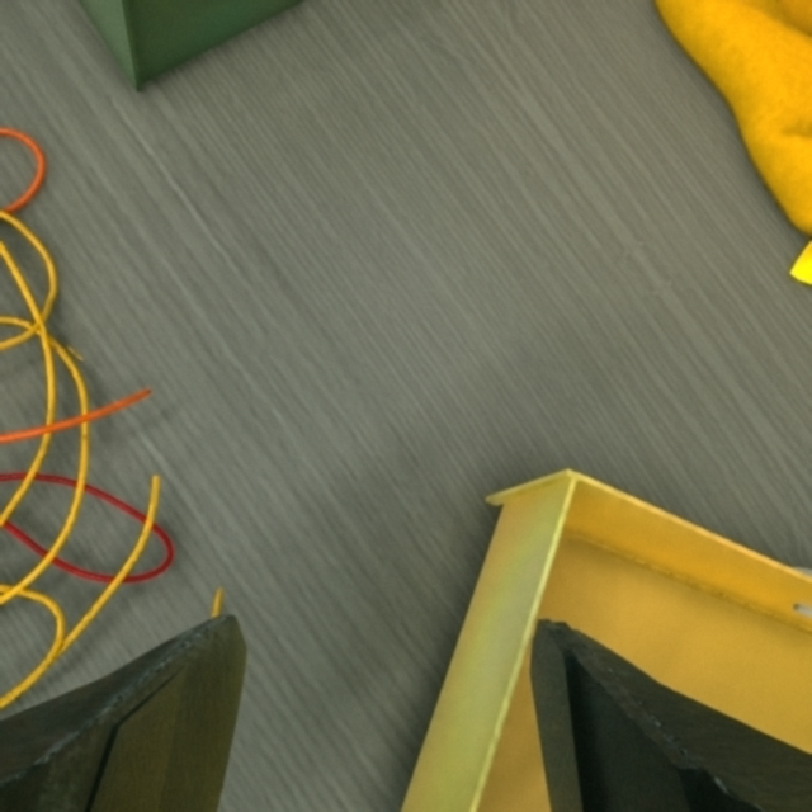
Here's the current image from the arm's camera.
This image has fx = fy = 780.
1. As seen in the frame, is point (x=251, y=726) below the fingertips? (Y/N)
Y.
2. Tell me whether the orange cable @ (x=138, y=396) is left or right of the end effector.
Left!
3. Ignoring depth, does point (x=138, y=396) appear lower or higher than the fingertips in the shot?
In the shot, point (x=138, y=396) appears higher than the fingertips.
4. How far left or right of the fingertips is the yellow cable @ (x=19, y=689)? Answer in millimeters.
94 mm to the left, approximately.
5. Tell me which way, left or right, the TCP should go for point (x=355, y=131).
Easy: left.
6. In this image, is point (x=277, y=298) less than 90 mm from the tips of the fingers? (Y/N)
N
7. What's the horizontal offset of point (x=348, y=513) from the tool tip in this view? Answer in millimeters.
17 mm to the left, more or less.
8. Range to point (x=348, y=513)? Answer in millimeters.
242 mm.
